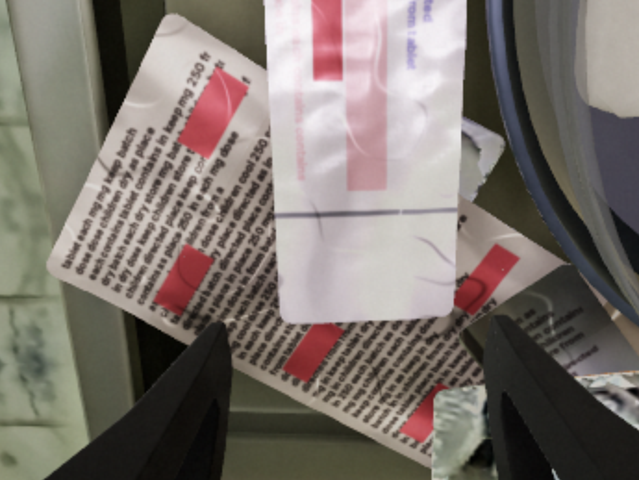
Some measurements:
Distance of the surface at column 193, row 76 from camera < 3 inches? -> no
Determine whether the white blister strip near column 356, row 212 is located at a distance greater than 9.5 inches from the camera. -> no
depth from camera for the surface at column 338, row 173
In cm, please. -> 13.4
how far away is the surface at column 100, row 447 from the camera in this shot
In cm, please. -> 8.1
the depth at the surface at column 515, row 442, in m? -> 0.106
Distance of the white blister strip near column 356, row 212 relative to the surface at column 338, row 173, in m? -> 0.010
